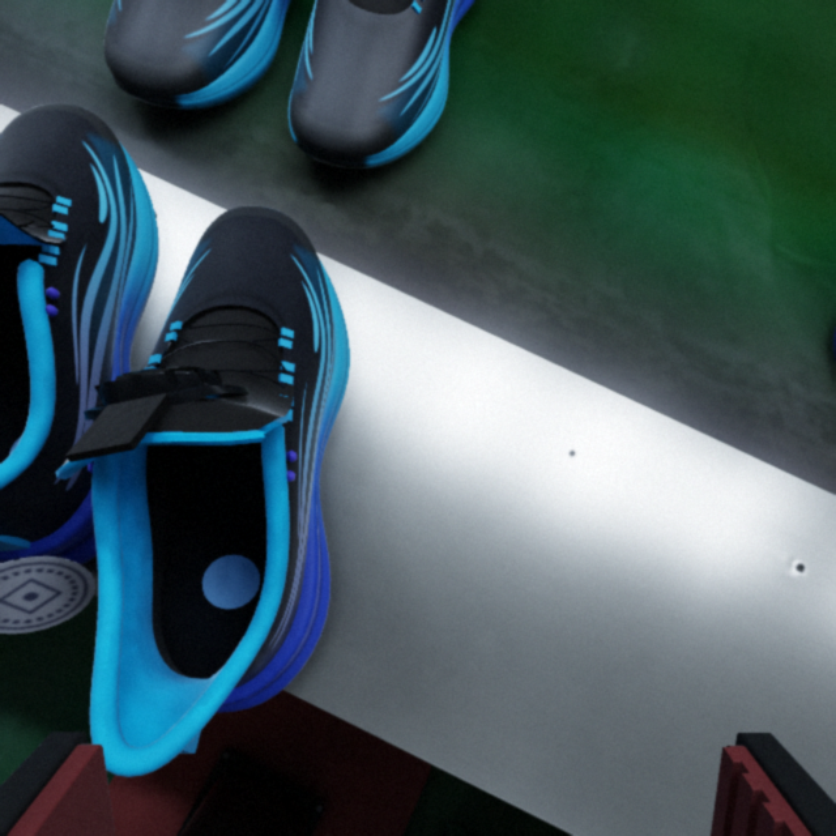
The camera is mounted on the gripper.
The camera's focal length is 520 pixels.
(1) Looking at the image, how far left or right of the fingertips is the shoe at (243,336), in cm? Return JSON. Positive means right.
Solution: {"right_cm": -8.1}
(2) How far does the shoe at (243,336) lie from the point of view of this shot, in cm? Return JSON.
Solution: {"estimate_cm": 24.5}
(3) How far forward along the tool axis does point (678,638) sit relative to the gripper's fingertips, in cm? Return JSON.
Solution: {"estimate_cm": 19.2}
